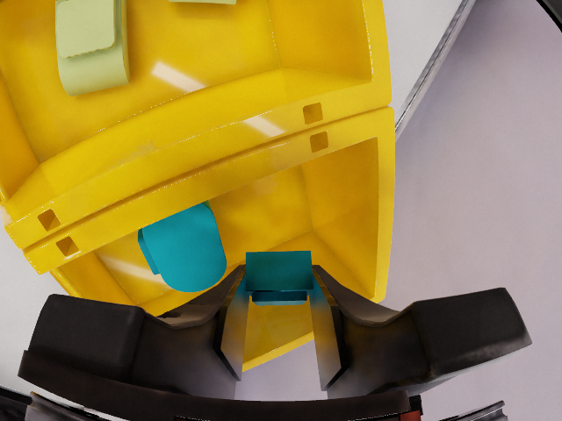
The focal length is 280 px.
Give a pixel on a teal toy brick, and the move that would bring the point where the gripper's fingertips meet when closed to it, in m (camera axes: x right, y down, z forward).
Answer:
[286, 267], offset (0.004, 0.000, -0.014)

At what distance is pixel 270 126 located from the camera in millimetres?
79

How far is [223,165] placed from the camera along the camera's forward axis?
0.079m

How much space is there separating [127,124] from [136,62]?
3.4 centimetres

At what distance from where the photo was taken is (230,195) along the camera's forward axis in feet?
0.562

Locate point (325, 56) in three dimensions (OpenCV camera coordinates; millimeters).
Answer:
(18, -64, 102)

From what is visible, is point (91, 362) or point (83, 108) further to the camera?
point (83, 108)

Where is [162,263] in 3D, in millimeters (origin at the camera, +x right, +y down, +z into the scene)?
(-64, 28, 138)

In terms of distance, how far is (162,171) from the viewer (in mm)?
73

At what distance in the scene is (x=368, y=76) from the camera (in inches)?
3.37

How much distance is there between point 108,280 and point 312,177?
15.0 centimetres

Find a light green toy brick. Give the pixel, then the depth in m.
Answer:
(91, 52), 0.086 m

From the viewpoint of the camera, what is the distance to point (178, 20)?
0.361ft

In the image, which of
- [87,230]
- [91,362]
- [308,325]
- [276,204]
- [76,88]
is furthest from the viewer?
[276,204]

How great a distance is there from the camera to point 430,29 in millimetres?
168

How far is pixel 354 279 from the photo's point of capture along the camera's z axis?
16.8cm

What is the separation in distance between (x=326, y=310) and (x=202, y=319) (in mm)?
46

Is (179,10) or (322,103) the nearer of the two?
(322,103)

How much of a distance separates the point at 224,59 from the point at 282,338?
156 mm
